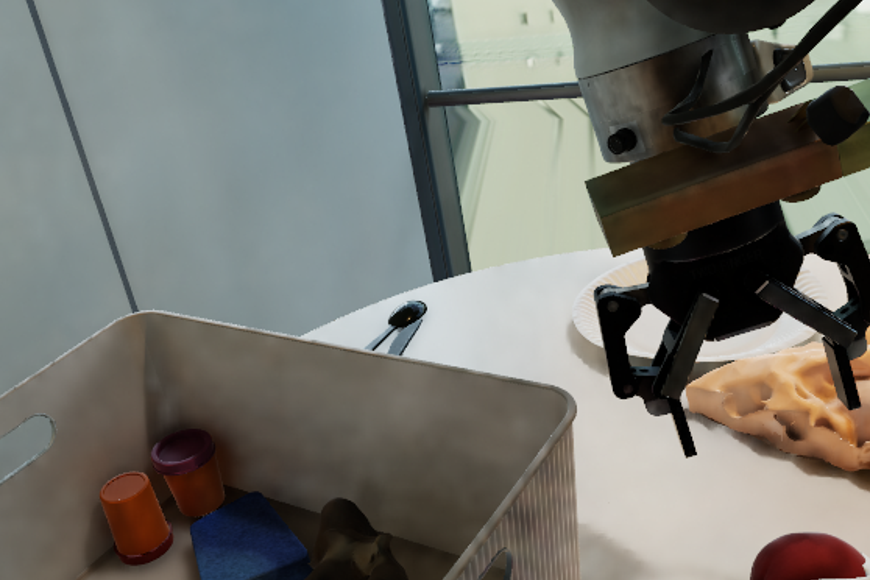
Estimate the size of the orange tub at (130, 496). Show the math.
Real span ≈ 6.1 cm
Edge pixels: (118, 475), (148, 551)
Apparent span = sqrt((148 - 118)^2 + (551 - 475)^2) = 82 px
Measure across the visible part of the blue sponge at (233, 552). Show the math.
Real span ≈ 6.8 cm
Edge pixels: (198, 566), (291, 530)
Apparent span = sqrt((291 - 198)^2 + (566 - 530)^2) = 100 px
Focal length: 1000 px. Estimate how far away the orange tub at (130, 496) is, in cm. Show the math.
Depth = focal length * real span / apparent span = 1000 * 6.1 / 82 = 74.4 cm
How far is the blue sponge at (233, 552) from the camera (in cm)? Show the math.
Depth = focal length * real span / apparent span = 1000 * 6.8 / 100 = 68.0 cm
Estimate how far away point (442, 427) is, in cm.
64.5
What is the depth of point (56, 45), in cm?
111.4
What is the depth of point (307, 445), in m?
0.727
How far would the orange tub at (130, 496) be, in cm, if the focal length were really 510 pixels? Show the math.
Depth = focal length * real span / apparent span = 510 * 6.1 / 82 = 37.9 cm
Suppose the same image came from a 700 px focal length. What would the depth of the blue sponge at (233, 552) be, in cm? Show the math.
Depth = focal length * real span / apparent span = 700 * 6.8 / 100 = 47.6 cm
